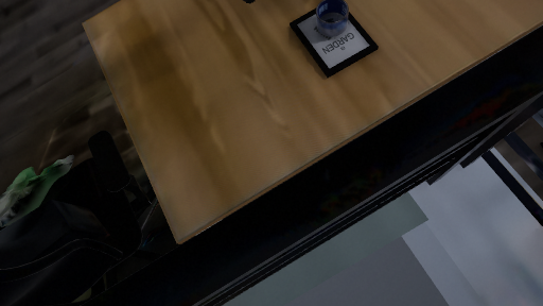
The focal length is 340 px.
What's the distance to point (102, 233) from the camera position?
A) 113.9cm
B) 55.3cm
A) 113.9cm
Along the viewing direction, how far away is point (105, 155)?
A) 111.2cm
B) 504.2cm
C) 52.2cm
D) 236.8cm
A) 111.2cm
How do point (104, 261) and point (10, 191) compare, which is closer to the camera?
A) point (104, 261)
B) point (10, 191)
A) point (104, 261)
In terms of distance to the camera, which is greater: point (323, 24) or point (53, 225)?
A) point (53, 225)
B) point (323, 24)
A) point (53, 225)
What's the distance from my viewpoint to point (114, 219)?
A) 121.7cm
B) 60.0cm
C) 246.7cm
D) 29.6cm
A) 121.7cm
